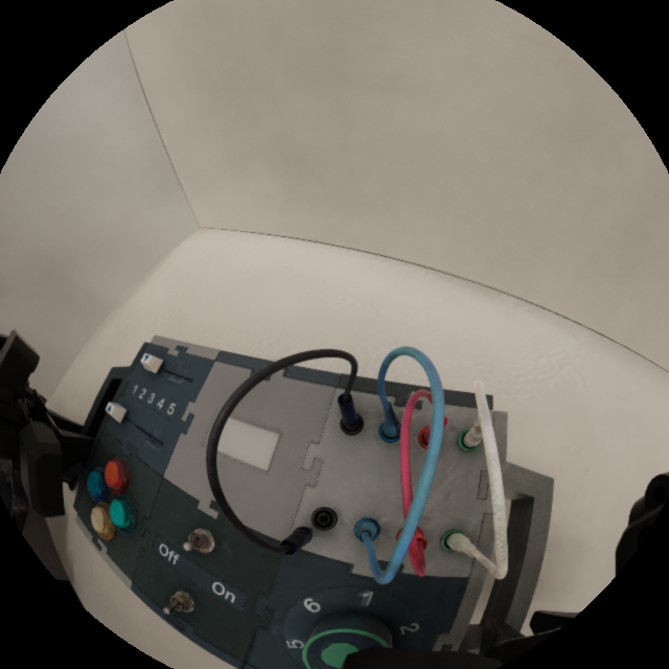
The white wire @ x=501, y=548 lies at roughly 3 centimeters from the camera.
From where the picture was taken, the black wire @ x=234, y=523 is about 5 centimeters away.
Seen from the camera, the red wire @ x=411, y=404 lies at a depth of 7 centimeters.
The camera is separated from the point at x=193, y=458 by 14 centimeters.
Relative to the camera, the point at x=177, y=476 sits at a depth of 13 centimeters.
In the real scene, the white wire @ x=501, y=548 and the red wire @ x=411, y=404 are separated by 4 centimeters, point to point.
The straight-line distance between the dark blue wire plug @ x=352, y=417 and the black wire @ x=234, y=523 is 8 centimeters.
